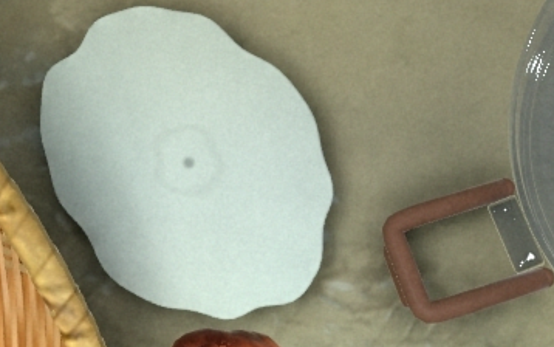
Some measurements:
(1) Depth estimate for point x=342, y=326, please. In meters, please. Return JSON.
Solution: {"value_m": 0.224}
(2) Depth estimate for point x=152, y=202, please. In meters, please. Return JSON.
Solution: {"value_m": 0.214}
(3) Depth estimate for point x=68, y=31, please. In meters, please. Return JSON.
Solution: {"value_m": 0.227}
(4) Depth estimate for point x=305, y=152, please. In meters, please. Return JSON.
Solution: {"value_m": 0.218}
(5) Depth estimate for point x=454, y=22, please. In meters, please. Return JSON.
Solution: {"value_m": 0.236}
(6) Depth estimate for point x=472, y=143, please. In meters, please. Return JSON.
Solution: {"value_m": 0.232}
